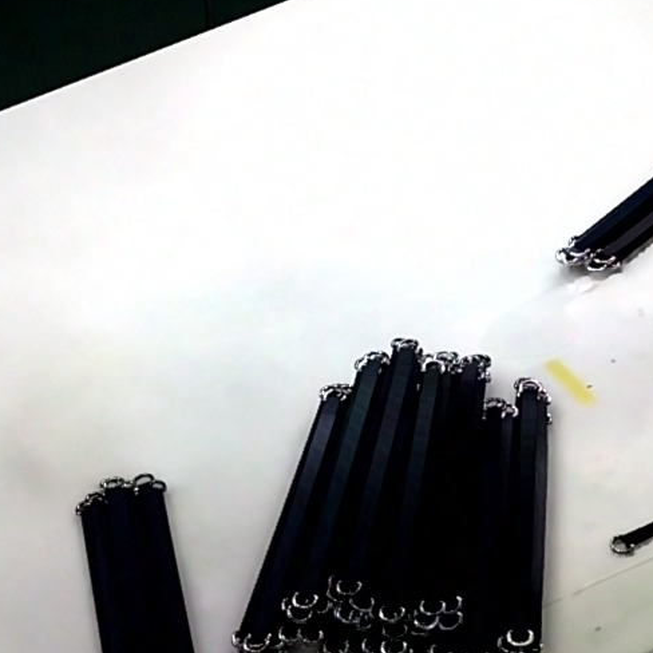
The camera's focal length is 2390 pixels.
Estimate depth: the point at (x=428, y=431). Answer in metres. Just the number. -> 2.42
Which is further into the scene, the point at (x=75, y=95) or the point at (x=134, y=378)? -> point at (x=75, y=95)
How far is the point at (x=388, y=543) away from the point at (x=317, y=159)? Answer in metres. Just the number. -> 0.70
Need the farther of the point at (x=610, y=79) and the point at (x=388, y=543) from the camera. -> point at (x=610, y=79)
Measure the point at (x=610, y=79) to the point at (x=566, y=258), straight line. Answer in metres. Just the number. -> 0.37
